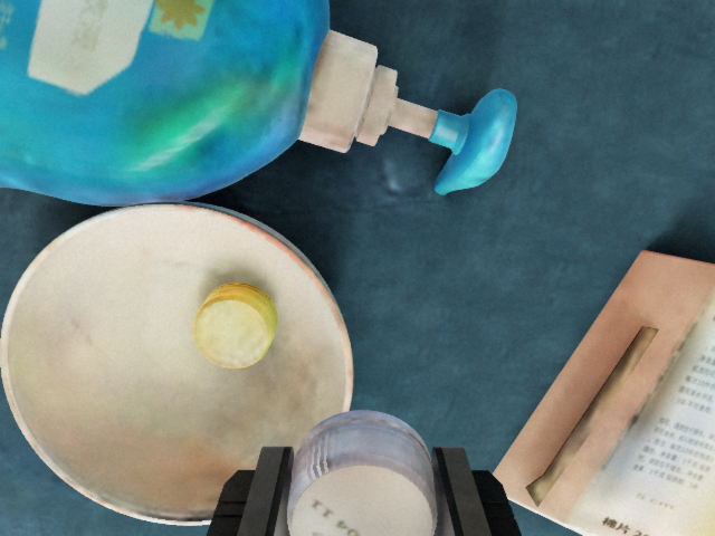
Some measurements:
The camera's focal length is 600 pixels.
Estimate the extra distance from the camera to pixel (x=503, y=254) compared with pixel (x=180, y=179). (in centimetres) Reply in plain English.
Answer: Roughly 7.6 cm.
Estimate the extra distance from the camera to pixel (x=145, y=63) compared with pixel (x=248, y=484). (in centimetres) Reply in plain English.
Answer: Roughly 3.2 cm.
Estimate the extra distance from the camera to pixel (x=390, y=34) compared with pixel (x=76, y=103). (in centimetres) Reply in plain English.
Answer: Roughly 6.6 cm.
distance pixel (x=248, y=484) and pixel (x=503, y=254)
(in centimetres) Reply in plain English.
Answer: About 15.6 cm.
Let me know the depth of pixel (x=215, y=436). (in centimetres) Reply in plain English.
Answer: I'd estimate 24.7 cm.
